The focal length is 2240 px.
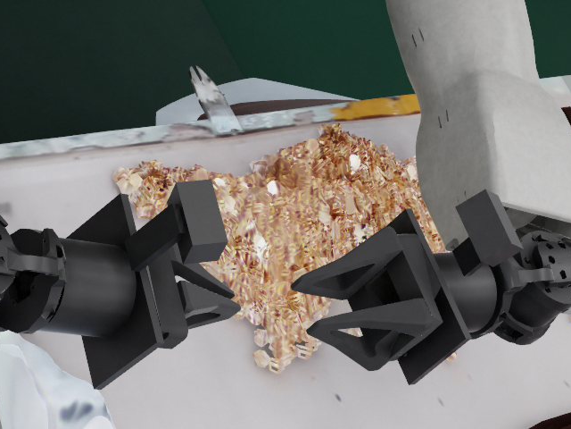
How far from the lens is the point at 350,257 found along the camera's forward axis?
148.9cm

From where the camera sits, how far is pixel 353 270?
152.2 centimetres

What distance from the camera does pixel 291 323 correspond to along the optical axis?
5.288ft

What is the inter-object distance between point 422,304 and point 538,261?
0.130 m

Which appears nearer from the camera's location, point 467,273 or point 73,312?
point 73,312

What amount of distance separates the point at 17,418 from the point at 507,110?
45.5 centimetres

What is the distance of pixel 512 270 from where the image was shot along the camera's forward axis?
1.555 meters

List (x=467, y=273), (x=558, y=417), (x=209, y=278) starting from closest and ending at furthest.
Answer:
1. (x=209, y=278)
2. (x=467, y=273)
3. (x=558, y=417)

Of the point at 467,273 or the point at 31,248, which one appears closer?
the point at 31,248

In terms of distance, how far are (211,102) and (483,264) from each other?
0.304 meters

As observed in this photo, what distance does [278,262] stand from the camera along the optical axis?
1.634 meters

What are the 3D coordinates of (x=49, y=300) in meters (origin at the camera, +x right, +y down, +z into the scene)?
(-0.138, 0.050, 1.307)

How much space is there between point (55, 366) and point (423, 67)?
1.391 feet

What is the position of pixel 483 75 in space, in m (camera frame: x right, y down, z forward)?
(0.146, -0.103, 1.659)

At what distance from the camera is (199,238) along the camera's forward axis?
1.301m

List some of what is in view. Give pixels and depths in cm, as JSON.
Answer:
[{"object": "grey forked strip", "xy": [210, 106], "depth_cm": 170.9}]

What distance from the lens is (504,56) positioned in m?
1.680

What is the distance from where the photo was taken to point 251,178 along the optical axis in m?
1.677
